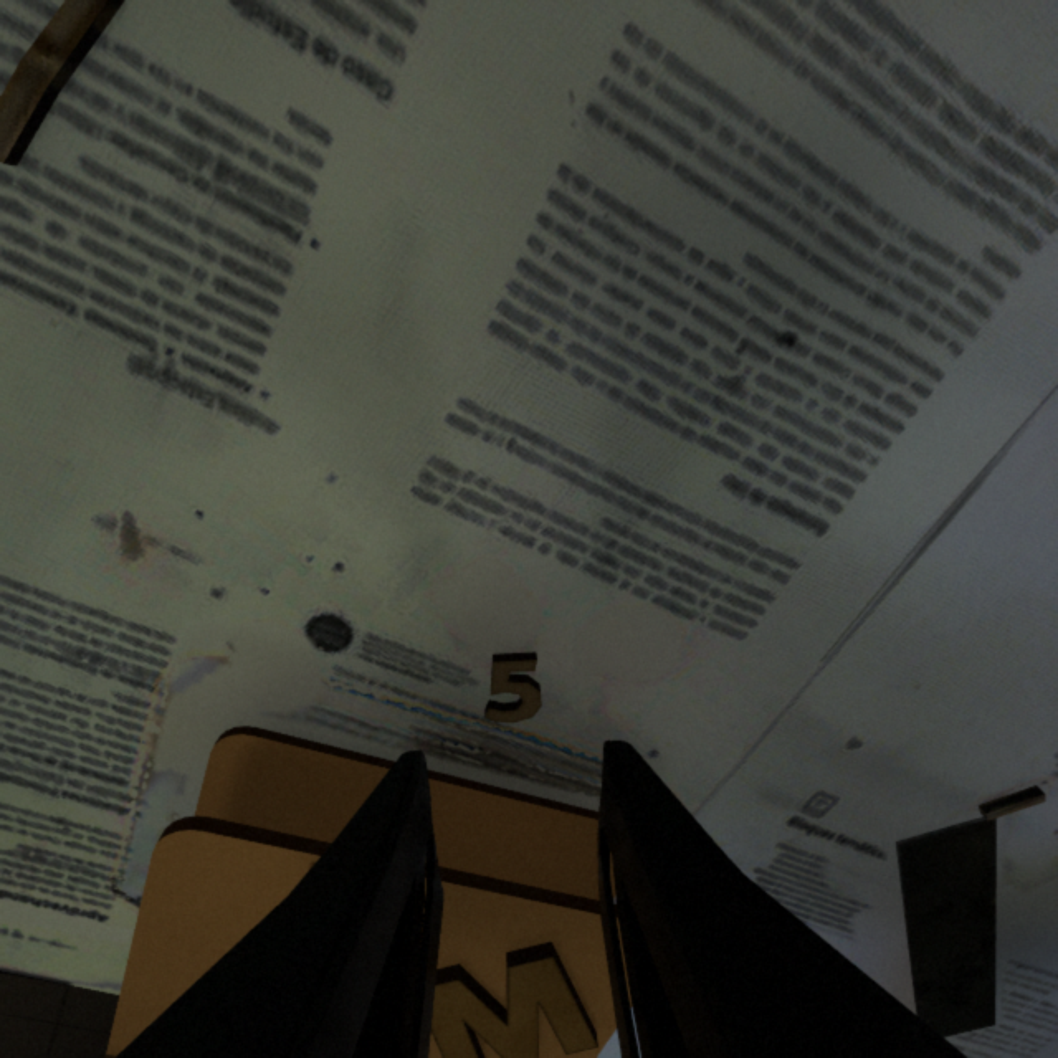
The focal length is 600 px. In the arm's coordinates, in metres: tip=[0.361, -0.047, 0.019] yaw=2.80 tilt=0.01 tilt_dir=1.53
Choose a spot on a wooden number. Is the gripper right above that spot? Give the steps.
Wooden number: at (524, 686)
Going straight down, the gripper lands at: (508, 674)
Gap right in the image ~ 0.003 m
Gap up in the image ~ -0.003 m
Image right, in the arm's axes = (cos(yaw), sin(yaw)) = (cos(2.80), sin(2.80)) = (-0.942, 0.335)
Image up, in the arm's axes = (-sin(yaw), cos(yaw)) = (-0.335, -0.942)
Move = gap right * image right + gap up * image up = 0.003 * (-0.942, 0.335) + (-0.003) * (-0.335, -0.942) = (-0.002, 0.004) m
New position = tip + move = (0.361, -0.047) + (-0.002, 0.004) = (0.359, -0.043) m
Length of the move = sqrt((-0.002)**2 + 0.004**2) = 0.004 m
Lined up (within 0.02 m)? 0.004 < 0.02, so yes
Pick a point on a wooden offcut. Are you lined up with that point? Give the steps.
Wooden offcut: at (76, 17)
Going straight down, the gripper lands at: (508, 674)
Gap right in the image ~ -0.049 m
Gap up in the image ~ 0.103 m
Image right, in the arm's axes = (cos(yaw), sin(yaw)) = (cos(2.80), sin(2.80)) = (-0.942, 0.335)
Image up, in the arm's axes = (-sin(yaw), cos(yaw)) = (-0.335, -0.942)
Move = gap right * image right + gap up * image up = -0.049 * (-0.942, 0.335) + 0.103 * (-0.335, -0.942) = (0.012, -0.113) m
New position = tip + move = (0.361, -0.047) + (0.012, -0.113) = (0.373, -0.160) m
Length of the move = sqrt(0.012**2 + (-0.113)**2) = 0.114 m
Lined up (within 0.02 m)? 0.114 >= 0.02, so no
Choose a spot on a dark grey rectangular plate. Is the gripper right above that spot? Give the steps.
Dark grey rectangular plate: at (951, 1002)
Going straight down, the gripper lands at: (508, 674)
Gap right in the image ~ 0.128 m
Gap up in the image ~ -0.132 m
Image right, in the arm's axes = (cos(yaw), sin(yaw)) = (cos(2.80), sin(2.80)) = (-0.942, 0.335)
Image up, in the arm's axes = (-sin(yaw), cos(yaw)) = (-0.335, -0.942)
Move = gap right * image right + gap up * image up = 0.128 * (-0.942, 0.335) + (-0.132) * (-0.335, -0.942) = (-0.076, 0.167) m
New position = tip + move = (0.361, -0.047) + (-0.076, 0.167) = (0.285, 0.120) m
Length of the move = sqrt((-0.076)**2 + 0.167**2) = 0.183 m
Lined up (within 0.02 m)? 0.183 >= 0.02, so no
